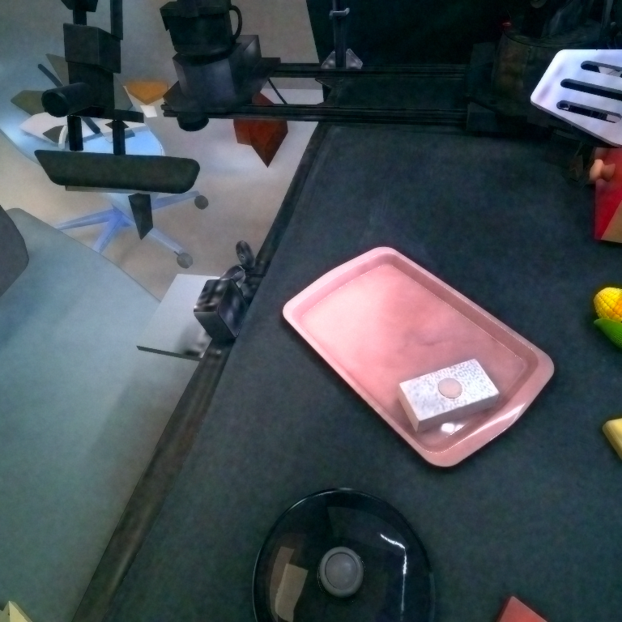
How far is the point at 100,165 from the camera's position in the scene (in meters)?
0.838

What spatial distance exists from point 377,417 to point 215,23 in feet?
2.129

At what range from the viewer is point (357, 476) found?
0.340m

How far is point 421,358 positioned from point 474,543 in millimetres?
153

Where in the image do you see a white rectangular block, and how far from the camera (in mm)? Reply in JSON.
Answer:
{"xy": [416, 397], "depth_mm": 353}

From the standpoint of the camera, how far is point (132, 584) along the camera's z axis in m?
0.304

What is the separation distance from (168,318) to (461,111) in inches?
21.00

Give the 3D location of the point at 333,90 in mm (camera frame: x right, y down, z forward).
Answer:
(40, -397, 791)

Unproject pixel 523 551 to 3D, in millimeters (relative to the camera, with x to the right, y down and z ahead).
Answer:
(144, 163, 298)

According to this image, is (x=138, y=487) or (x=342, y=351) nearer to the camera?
(x=138, y=487)

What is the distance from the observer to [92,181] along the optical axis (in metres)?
0.818

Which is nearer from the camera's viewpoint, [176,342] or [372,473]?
[372,473]

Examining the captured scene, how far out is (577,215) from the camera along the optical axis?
518 millimetres

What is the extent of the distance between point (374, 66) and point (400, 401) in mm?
677

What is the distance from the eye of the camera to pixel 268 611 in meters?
0.277

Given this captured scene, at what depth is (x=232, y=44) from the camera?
2.315 feet

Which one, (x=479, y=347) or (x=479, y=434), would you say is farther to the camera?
(x=479, y=347)

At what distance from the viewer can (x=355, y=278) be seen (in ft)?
1.562
